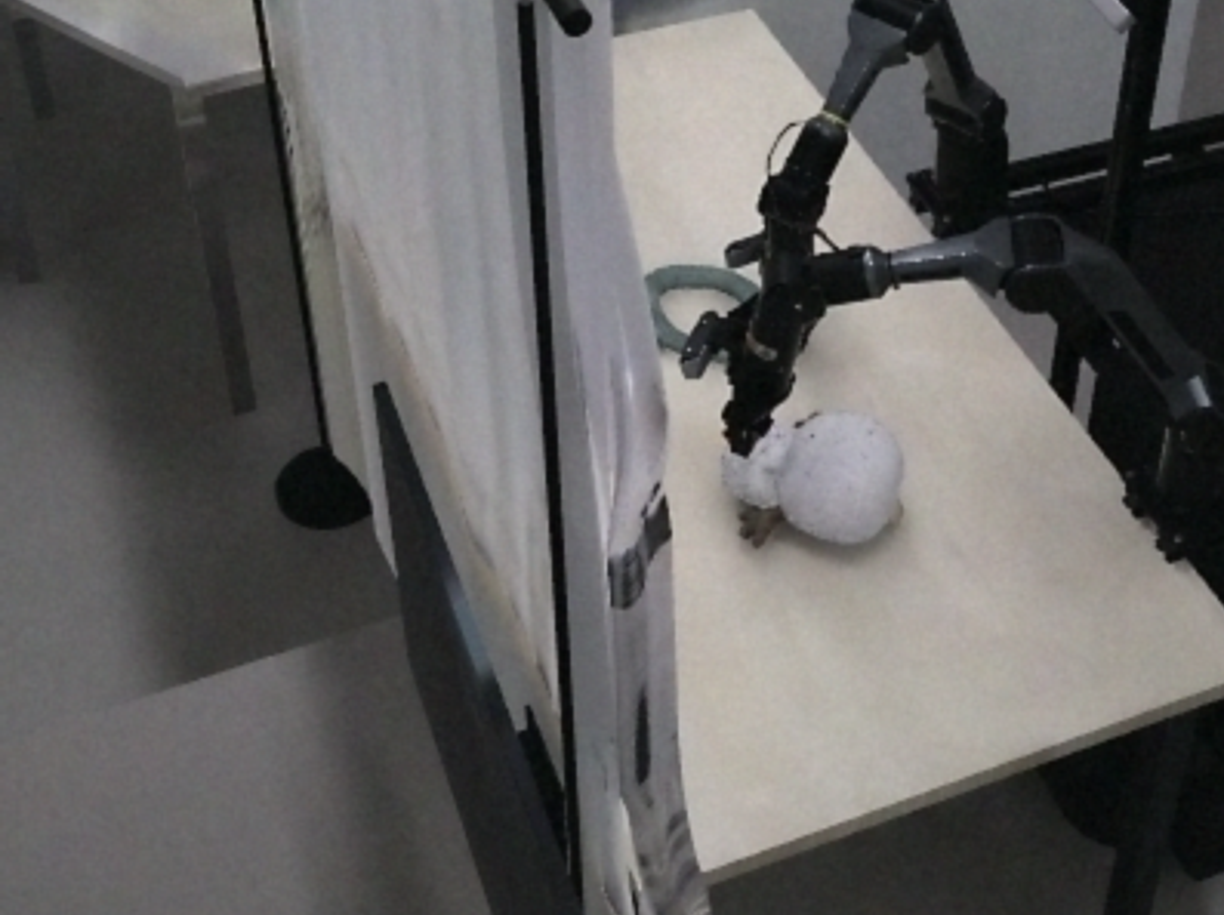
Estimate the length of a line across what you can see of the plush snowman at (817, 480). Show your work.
Physical span ≈ 19.7 cm
Edges: (734, 495), (906, 466)
Apparent span = √((906 - 734)² + (495 - 466)²) = 174 px
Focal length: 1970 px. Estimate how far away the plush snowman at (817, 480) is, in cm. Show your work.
Depth = focal length × physical span / apparent span = 1970 × 19.7 / 174 = 223.0 cm
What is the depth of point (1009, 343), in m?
2.493
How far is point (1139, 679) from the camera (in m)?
2.070
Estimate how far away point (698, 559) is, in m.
2.186
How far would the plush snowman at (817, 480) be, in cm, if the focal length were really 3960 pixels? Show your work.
Depth = focal length × physical span / apparent span = 3960 × 19.7 / 174 = 448.3 cm
